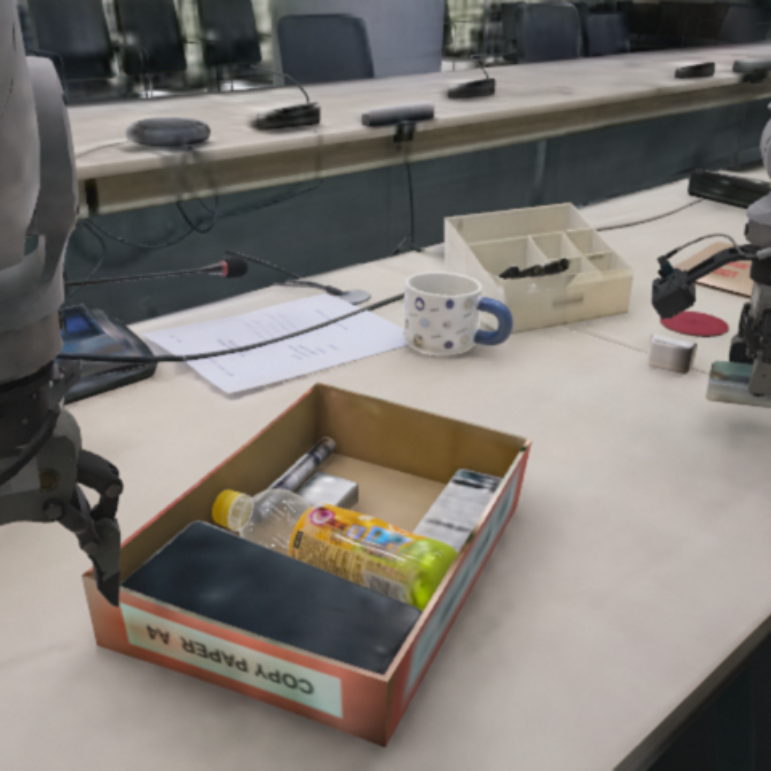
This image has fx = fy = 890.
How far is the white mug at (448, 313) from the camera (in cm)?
111.5
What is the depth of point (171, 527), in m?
0.696
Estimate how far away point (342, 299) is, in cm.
130.5
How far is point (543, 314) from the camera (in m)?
1.217
